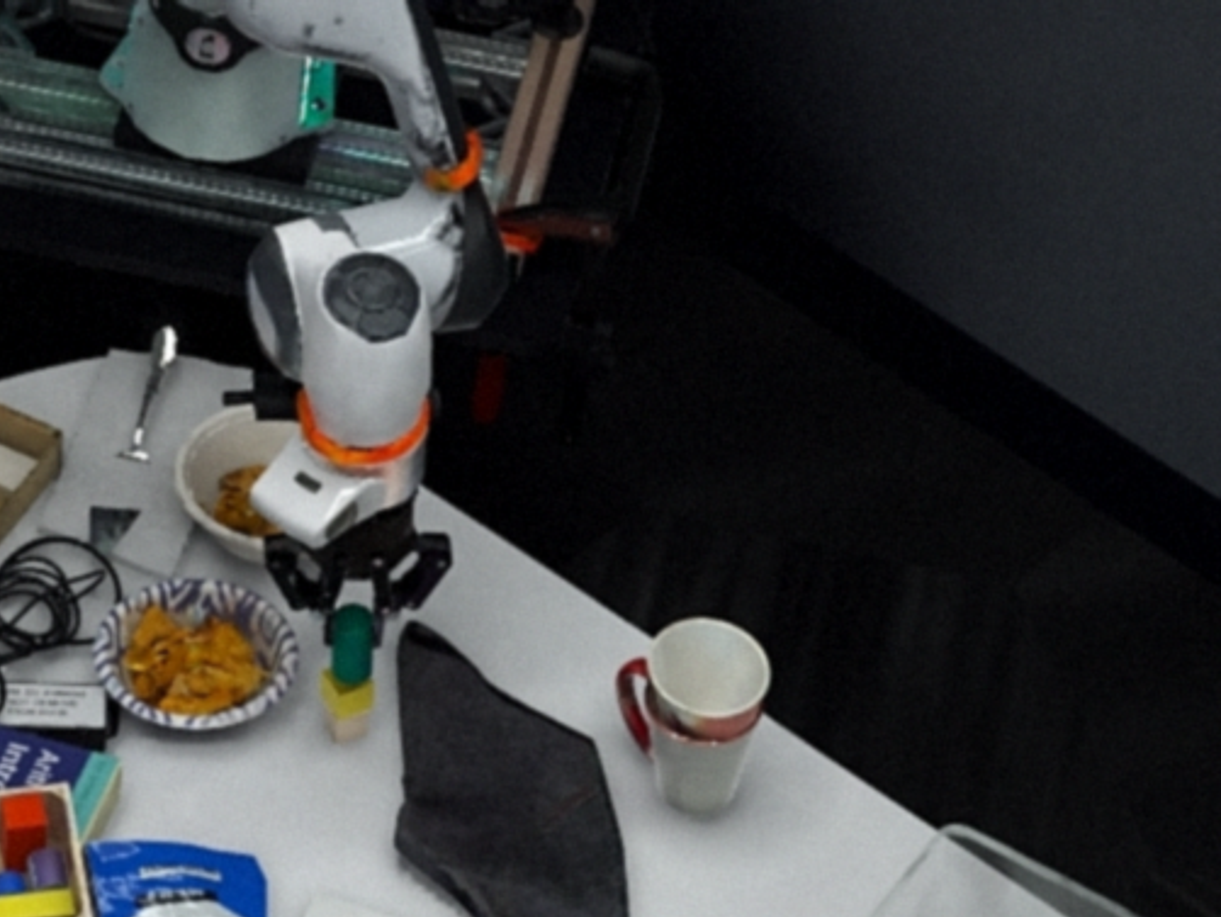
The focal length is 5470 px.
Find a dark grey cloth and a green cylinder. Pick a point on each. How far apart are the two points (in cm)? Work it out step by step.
Dark grey cloth: pixel (516, 840), depth ≈ 399.7 cm
Green cylinder: pixel (346, 670), depth ≈ 399.5 cm
Gap in the image plane ≈ 17.6 cm
Depth gap = 399.7 − 399.5 = 0.2 cm
Straight-line distance = √(gap in the image plane² + depth gap²) = √(17.6² + 0.2²) = 17.6 cm
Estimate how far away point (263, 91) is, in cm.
425.3
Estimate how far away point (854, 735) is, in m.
5.147
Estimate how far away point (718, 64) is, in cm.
542.6
